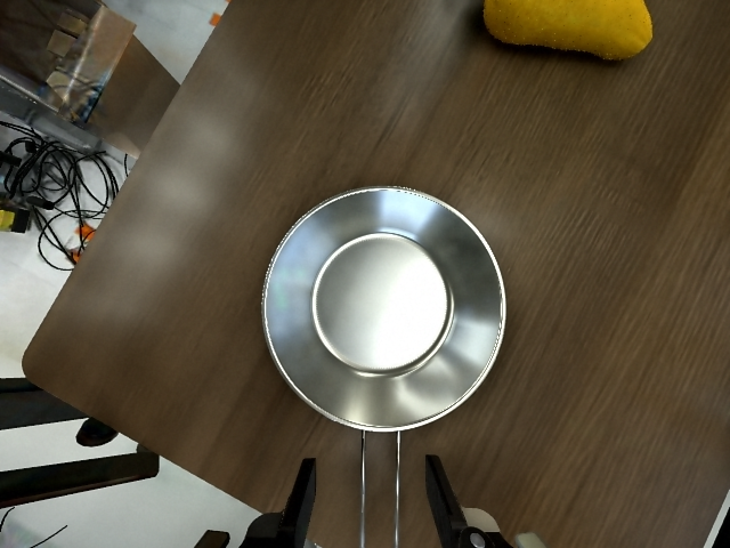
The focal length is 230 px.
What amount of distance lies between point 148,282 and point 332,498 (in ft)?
0.612

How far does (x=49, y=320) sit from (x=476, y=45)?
34.7cm

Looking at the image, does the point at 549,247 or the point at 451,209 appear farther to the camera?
the point at 549,247

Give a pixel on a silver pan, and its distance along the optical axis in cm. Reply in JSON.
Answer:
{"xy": [397, 262], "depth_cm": 15.2}

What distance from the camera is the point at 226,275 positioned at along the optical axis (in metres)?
0.154

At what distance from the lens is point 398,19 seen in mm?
162

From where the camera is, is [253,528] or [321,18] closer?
[253,528]

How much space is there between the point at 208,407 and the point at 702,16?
0.433 m

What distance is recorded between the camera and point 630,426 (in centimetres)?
14.9

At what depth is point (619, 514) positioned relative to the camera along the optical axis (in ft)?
0.480

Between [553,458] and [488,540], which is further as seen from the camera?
[553,458]

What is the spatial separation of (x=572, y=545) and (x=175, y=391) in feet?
0.899

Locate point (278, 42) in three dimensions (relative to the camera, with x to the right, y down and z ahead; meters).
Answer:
(-0.061, -0.163, 0.161)

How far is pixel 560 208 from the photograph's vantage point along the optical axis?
0.509ft

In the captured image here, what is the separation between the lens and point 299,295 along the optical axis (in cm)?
14.4

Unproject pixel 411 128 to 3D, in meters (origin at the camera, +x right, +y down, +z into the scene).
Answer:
(0.032, -0.100, 0.158)

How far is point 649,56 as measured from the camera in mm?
160

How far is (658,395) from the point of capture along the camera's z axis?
0.149 meters
